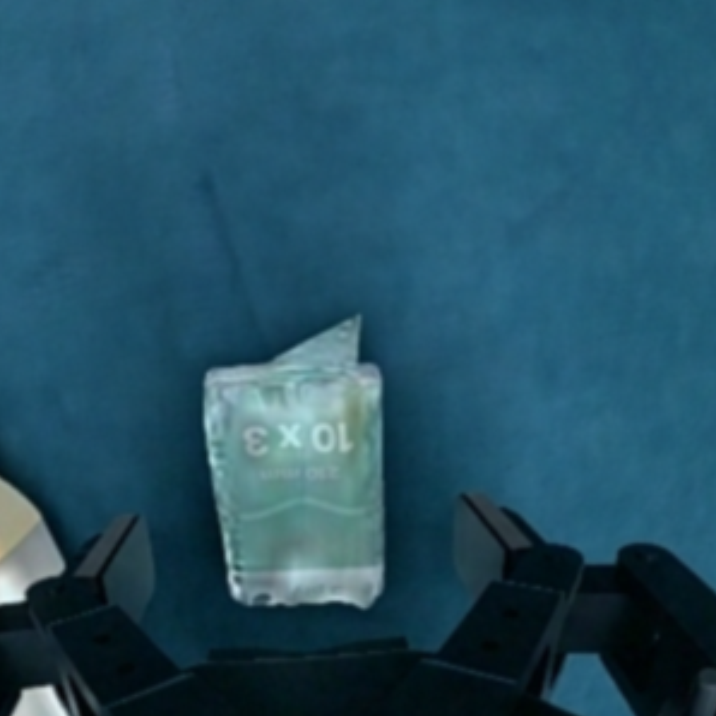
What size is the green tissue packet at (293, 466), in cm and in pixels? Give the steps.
Physical size ≈ 8.0 cm
Edges: (292, 348), (296, 602)
Size in the image = √((296 - 292)² + (602 - 348)²) = 254 px
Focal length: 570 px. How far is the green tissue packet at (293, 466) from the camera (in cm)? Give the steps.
Distance = focal length · physical size / size in the image = 570 · 8.0 / 254 = 18.0 cm
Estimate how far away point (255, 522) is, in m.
0.168
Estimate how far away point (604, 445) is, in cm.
18.5
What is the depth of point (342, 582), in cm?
17.2
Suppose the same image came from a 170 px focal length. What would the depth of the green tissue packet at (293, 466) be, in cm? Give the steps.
Distance = focal length · physical size / size in the image = 170 · 8.0 / 254 = 5.4 cm
